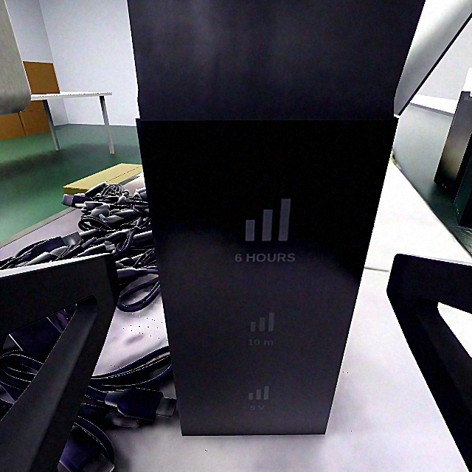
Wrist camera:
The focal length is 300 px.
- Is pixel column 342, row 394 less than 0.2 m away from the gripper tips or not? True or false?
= True.
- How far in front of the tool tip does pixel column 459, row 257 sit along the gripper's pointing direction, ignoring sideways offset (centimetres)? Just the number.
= 12.9
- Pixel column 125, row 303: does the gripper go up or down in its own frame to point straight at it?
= down
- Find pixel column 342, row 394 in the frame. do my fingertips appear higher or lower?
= Higher.
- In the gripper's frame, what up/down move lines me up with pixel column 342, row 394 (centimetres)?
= down by 7.1
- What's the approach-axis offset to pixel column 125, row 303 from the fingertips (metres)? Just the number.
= 0.075
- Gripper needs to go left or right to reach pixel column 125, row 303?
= left
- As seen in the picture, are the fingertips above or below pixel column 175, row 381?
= Above.
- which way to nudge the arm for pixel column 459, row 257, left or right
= right
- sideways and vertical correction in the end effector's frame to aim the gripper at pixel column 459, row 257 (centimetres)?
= right by 17.0, down by 6.3
